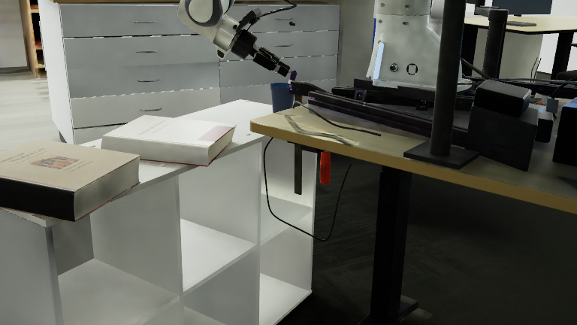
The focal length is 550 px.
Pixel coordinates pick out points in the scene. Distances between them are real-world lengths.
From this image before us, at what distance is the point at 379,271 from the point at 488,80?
77.1cm

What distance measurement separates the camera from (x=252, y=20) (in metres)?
1.510

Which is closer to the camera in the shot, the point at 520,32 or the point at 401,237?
the point at 401,237

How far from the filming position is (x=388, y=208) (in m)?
1.436

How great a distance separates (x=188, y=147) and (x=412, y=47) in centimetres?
50.3

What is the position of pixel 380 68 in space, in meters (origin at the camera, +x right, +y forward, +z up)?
(0.193, 1.150, 0.196)

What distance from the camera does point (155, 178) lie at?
109.0 cm

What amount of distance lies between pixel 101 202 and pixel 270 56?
29.75 inches

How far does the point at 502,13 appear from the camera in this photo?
139.4cm

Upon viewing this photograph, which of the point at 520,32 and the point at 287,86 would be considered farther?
the point at 520,32

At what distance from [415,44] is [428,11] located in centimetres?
8.5

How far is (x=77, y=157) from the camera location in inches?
40.19

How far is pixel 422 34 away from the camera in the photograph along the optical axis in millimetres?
1115

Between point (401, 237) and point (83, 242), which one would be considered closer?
point (83, 242)

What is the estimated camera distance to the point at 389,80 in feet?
3.747

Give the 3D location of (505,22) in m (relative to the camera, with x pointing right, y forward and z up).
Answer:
(0.565, 1.432, 0.363)

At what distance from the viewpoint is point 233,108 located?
165.0cm
